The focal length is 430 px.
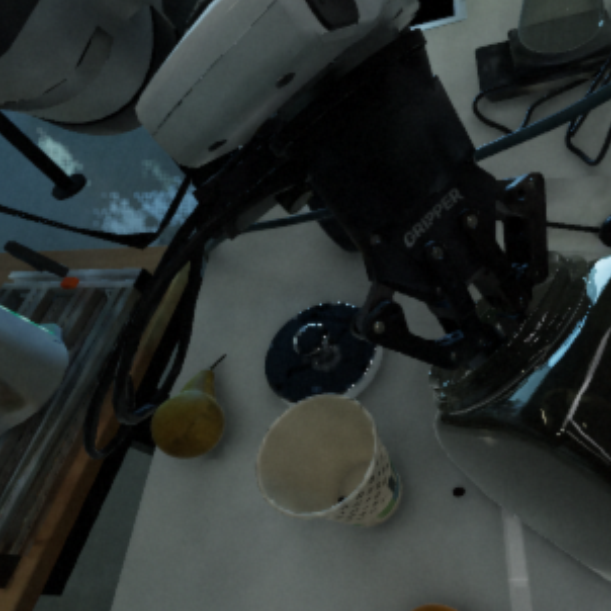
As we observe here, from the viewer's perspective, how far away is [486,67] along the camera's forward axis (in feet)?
2.178

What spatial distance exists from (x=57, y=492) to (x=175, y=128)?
2.120 feet

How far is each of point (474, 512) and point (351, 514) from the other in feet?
0.362

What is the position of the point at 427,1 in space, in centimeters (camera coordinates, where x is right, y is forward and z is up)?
(30.3, 105.3, 63.6)

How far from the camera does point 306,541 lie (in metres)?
0.369

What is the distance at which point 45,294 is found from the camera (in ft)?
2.927

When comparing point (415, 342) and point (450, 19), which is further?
point (450, 19)

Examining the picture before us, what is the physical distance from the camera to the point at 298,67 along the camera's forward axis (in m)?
0.143

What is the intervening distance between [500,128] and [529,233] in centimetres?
43.3

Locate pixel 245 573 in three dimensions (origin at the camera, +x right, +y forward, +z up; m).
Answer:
(-0.046, 0.378, -0.241)

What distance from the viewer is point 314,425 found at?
340mm

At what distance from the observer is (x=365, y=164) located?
19.4 cm

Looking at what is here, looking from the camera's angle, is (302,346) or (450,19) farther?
(450,19)

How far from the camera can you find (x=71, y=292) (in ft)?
2.906

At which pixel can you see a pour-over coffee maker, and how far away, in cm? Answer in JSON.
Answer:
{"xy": [565, 1], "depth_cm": 55.4}

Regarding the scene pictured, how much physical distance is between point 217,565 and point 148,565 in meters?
0.073

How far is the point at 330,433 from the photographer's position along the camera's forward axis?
35.0 cm

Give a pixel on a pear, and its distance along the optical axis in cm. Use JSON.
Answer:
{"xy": [172, 421], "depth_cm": 44.2}
